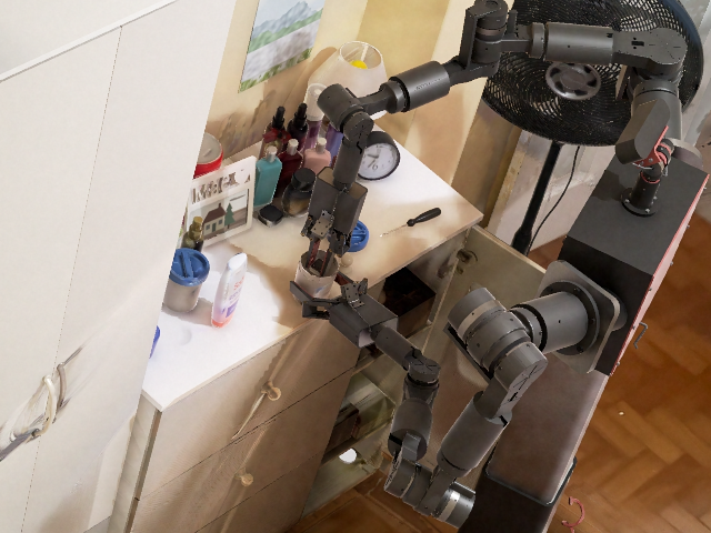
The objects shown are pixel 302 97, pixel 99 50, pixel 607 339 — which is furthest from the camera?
pixel 302 97

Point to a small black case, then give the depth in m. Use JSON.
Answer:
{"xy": [272, 218], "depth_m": 4.650}

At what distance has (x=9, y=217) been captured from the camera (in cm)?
352.7

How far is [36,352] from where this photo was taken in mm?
3870

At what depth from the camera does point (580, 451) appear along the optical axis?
225.92 inches

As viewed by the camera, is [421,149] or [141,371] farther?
[421,149]

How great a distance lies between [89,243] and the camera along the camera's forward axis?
3765 millimetres

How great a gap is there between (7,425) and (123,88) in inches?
28.95

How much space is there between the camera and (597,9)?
486.9 cm

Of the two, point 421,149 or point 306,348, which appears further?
point 421,149

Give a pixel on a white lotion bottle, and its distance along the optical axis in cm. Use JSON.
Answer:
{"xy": [226, 310], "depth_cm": 439.2}

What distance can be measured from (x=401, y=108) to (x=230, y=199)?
1.471 feet

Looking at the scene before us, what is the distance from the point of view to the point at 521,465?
4.53 meters

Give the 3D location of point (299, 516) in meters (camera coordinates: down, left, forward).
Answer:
(0.560, 0.125, 5.213)

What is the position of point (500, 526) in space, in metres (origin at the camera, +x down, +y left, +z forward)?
(0.519, -0.289, 4.646)

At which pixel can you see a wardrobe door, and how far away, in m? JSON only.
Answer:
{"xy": [122, 298], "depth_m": 3.974}

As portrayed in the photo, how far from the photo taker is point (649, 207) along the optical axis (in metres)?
4.09

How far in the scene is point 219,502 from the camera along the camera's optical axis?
15.734ft

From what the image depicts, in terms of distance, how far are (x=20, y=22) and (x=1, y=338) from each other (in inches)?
24.50

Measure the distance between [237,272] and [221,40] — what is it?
772mm

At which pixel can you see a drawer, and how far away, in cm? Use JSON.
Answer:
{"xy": [242, 456], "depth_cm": 472.5}
